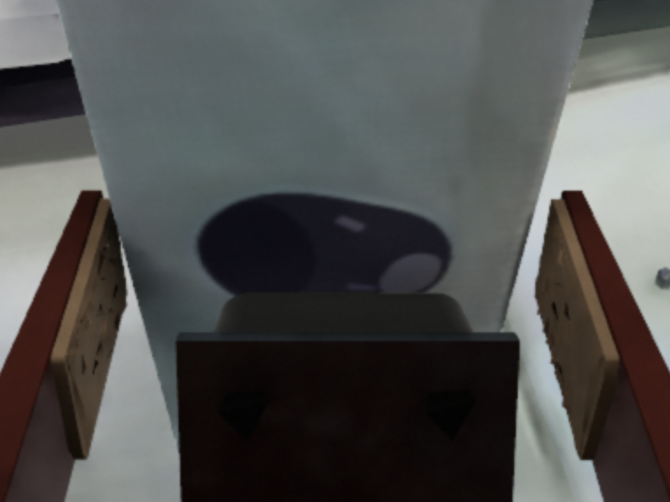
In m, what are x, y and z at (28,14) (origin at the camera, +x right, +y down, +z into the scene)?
(-0.100, -0.077, 0.307)

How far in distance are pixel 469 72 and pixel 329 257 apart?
0.05 metres

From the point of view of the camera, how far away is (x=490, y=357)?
7.6 cm

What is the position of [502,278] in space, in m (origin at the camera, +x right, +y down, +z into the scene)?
(0.030, 0.005, 0.174)

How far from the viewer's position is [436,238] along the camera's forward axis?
0.16 meters

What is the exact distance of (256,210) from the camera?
0.15 meters

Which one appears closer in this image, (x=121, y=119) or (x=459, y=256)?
(x=121, y=119)

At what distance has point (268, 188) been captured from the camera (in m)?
0.15

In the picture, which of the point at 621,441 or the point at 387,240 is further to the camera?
the point at 387,240

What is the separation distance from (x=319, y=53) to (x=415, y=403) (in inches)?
2.55

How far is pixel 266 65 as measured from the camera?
13.0 centimetres

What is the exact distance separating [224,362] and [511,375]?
2.3cm

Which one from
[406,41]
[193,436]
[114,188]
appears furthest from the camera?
[114,188]

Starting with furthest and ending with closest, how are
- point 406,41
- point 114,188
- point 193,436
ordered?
1. point 114,188
2. point 406,41
3. point 193,436

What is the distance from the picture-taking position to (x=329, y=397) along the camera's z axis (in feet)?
0.25

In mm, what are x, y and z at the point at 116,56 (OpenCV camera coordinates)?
(-29, -26, 127)

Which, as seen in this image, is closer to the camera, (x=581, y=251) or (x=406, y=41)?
(x=406, y=41)

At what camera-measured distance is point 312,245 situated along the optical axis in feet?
0.54

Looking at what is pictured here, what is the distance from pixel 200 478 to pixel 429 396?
2.0 centimetres

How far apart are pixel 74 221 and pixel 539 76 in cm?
7.8

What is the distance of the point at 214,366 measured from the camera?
0.08 m

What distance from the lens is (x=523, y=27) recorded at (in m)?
0.13
